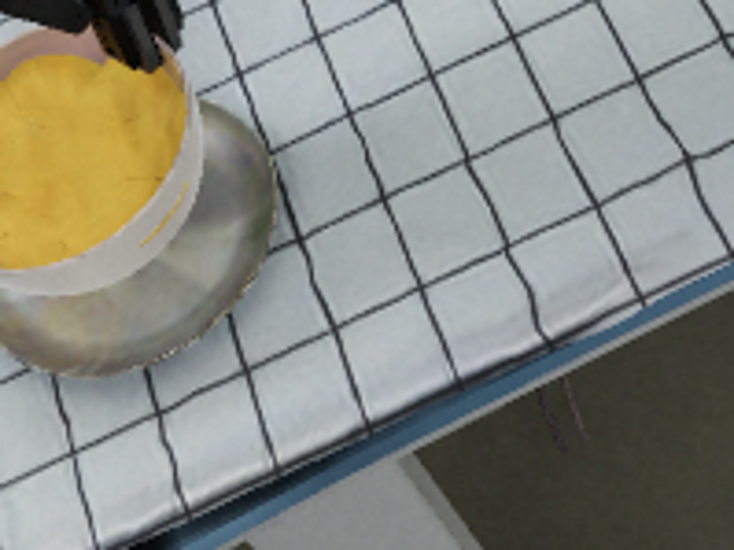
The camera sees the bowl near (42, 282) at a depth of 71 cm.
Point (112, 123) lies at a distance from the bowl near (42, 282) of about 7 cm.
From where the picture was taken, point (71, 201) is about 74 cm away.
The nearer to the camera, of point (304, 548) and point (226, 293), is point (226, 293).
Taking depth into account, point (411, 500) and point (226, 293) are 19 cm apart.
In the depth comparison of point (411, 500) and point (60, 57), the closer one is point (60, 57).
